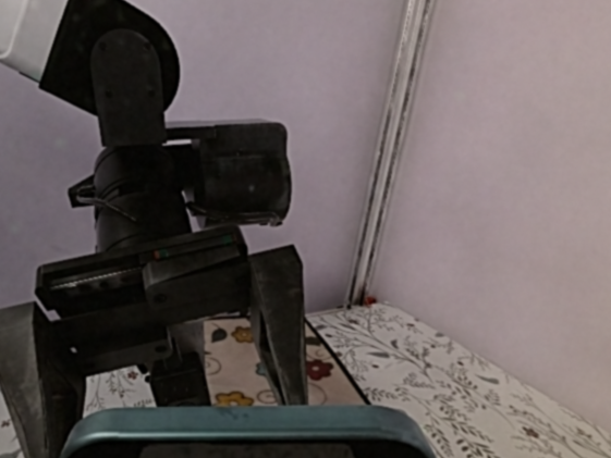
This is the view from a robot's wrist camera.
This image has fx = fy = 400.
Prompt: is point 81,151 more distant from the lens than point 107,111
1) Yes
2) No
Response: 1

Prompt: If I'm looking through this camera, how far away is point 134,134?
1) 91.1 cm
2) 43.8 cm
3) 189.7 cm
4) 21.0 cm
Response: 4

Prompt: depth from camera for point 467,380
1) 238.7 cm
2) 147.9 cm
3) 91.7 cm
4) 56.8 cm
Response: 4

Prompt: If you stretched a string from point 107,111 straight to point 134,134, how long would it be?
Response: 1.8 cm

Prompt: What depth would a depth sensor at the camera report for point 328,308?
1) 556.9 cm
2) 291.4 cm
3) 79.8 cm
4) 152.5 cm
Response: 3

